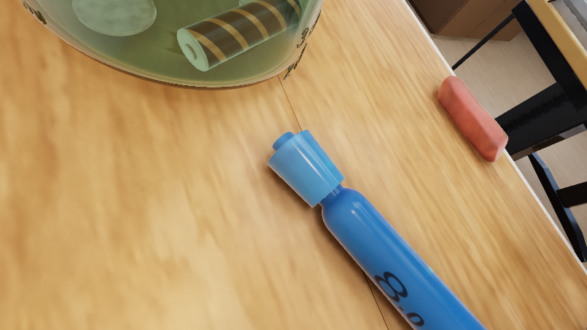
- length (the pink eraser) (cm): 5.4
